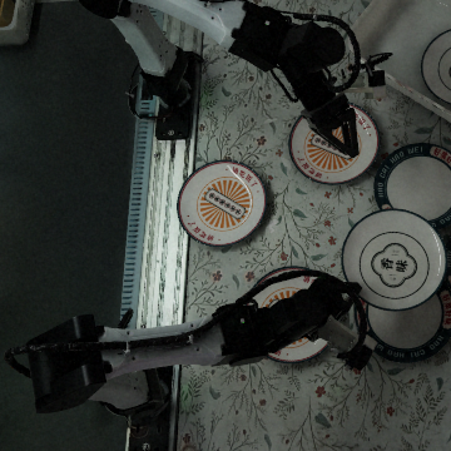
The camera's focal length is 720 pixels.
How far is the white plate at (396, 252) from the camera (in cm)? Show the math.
Actual span ~ 17.9 cm
Edge pixels: (340, 259), (447, 259)
Span in the image = 447 - 340 = 107 px
Depth = focal length * actual span / span in the image = 720 * 17.9 / 107 = 120.4 cm
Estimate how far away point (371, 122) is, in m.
1.398
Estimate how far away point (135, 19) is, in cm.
118.1
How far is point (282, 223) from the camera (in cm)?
137.6
